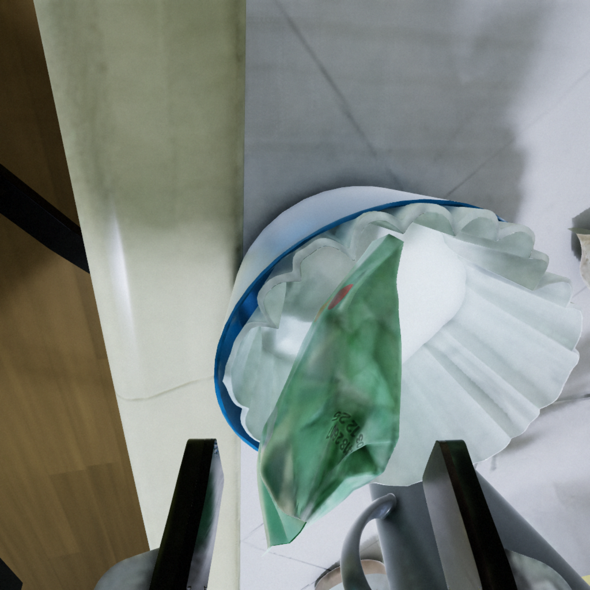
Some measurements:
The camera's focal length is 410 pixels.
How far do the arm's fingertips sit from pixel (199,60)?
Answer: Something like 11.8 cm.
State whether pixel (524,341) appears left or right of the gripper.
Answer: Pixel (524,341)? right.
Determine the axial distance between the fingertips and pixel (524,341).
Answer: 4.8 cm or so.
To get my fingers lined up with pixel (342,200), which way and how far do I move sideways?
Answer: It comes to 0.8 cm right.
